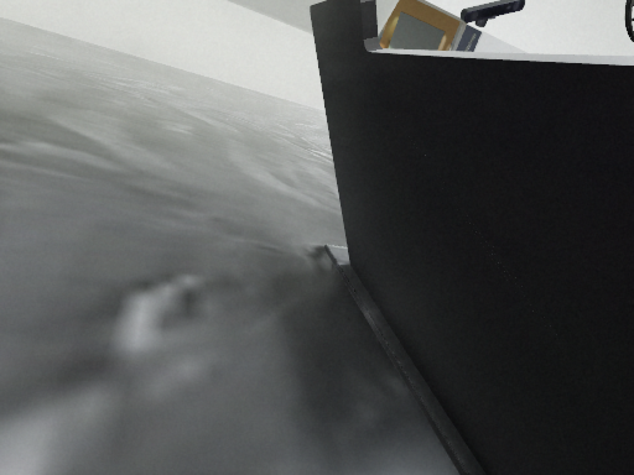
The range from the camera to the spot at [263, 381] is 7.7 cm.
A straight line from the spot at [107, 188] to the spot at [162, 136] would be 10.7 cm long.
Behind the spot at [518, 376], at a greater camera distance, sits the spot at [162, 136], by 18.4 cm.
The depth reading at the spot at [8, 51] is 35.2 cm.
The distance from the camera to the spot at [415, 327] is 8.4 cm.
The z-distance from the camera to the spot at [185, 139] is 24.5 cm.
